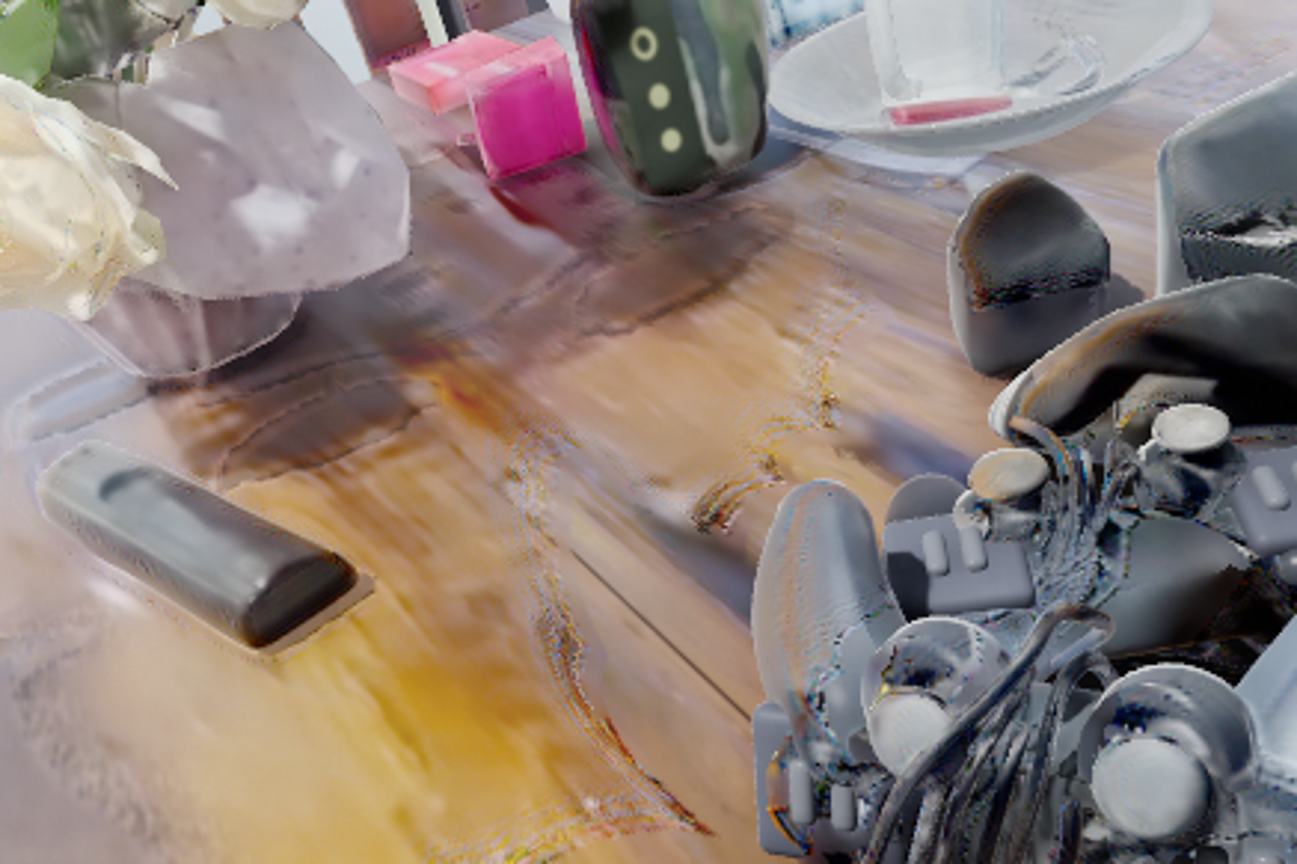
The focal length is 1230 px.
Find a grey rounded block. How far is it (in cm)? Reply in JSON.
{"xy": [224, 565], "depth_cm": 43.2}
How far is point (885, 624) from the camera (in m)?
0.270
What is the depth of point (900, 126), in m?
0.572
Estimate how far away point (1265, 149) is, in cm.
39.3
